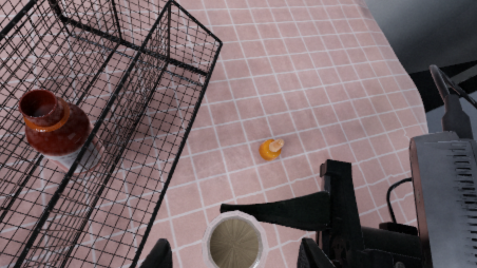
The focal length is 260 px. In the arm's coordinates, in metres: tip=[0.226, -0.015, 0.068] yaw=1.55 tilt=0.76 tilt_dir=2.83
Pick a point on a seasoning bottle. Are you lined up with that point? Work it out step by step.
Seasoning bottle: at (239, 251)
Spot straight below the gripper: (221, 250)
Error right in the image ≈ 0.009 m
Error up in the image ≈ -0.001 m
Image right, in the arm's axes = (cos(yaw), sin(yaw)) = (cos(1.55), sin(1.55)) = (0.021, 1.000)
Image up, in the arm's axes = (-sin(yaw), cos(yaw)) = (-1.000, 0.021)
Move = error right × image right + error up × image up = 0.009 × (0.021, 1.000) + (-0.001) × (-1.000, 0.021) = (0.001, 0.009) m
New position = tip + move = (0.226, -0.015) + (0.001, 0.009) = (0.227, -0.006) m
Length of the move = √(0.001² + 0.009²) = 0.009 m
Lined up (within 0.02 m)? 0.009 < 0.02, so yes
